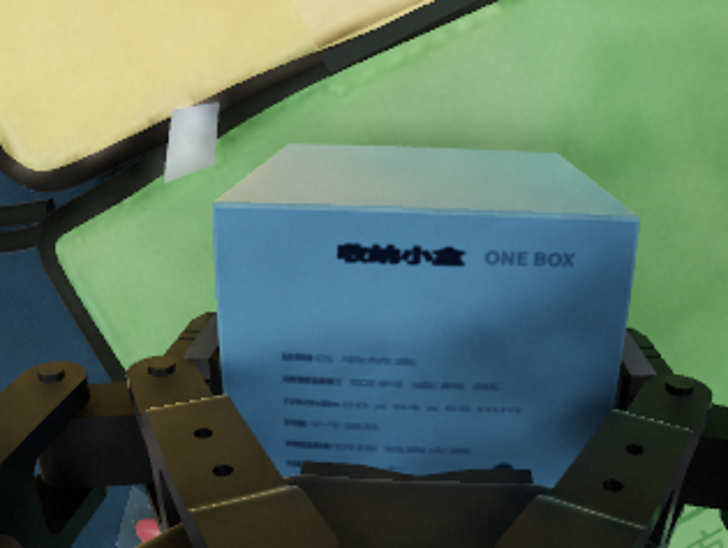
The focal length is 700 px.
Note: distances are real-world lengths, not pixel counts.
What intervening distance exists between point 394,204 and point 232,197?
1.07 inches

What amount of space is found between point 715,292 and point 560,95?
87 millimetres

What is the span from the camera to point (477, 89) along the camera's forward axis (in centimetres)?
19.9

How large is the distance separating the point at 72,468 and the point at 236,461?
4.6cm

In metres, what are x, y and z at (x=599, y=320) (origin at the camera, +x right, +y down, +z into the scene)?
(0.040, 0.008, 0.113)

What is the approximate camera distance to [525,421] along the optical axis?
0.393ft

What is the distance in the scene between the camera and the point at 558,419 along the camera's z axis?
11.9 cm

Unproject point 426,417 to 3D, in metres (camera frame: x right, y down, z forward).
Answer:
(0.011, 0.025, 0.121)

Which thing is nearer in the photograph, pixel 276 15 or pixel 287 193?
pixel 287 193

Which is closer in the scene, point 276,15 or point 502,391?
point 502,391

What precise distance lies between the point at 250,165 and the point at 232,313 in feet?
0.335

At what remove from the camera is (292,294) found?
115 mm

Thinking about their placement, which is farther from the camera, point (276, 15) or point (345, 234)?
point (276, 15)

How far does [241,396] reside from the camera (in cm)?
12.2

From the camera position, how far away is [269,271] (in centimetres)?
11.4

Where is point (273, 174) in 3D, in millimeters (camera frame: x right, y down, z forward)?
(-18, -19, 135)

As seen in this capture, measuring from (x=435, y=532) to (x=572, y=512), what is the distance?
17 mm

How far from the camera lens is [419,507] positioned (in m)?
0.082

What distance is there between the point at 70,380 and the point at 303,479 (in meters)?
0.046

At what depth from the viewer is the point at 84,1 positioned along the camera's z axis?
0.658 ft

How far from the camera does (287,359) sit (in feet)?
0.391
